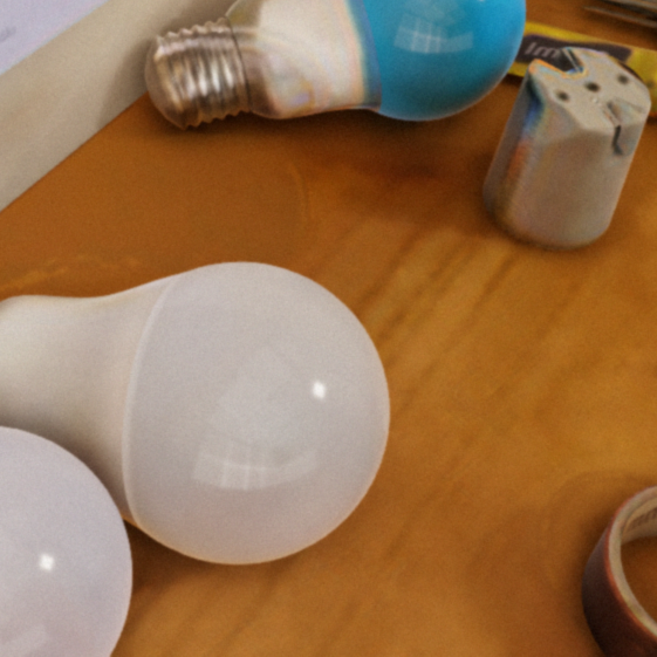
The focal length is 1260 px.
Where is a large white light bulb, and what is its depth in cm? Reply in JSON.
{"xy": [235, 452], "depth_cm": 22.1}
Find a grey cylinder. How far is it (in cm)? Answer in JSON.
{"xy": [587, 102], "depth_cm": 31.3}
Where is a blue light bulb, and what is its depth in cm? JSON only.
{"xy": [305, 42], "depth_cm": 32.8}
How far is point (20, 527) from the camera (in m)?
0.201
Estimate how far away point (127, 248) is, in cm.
31.5
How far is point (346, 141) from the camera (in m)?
0.354
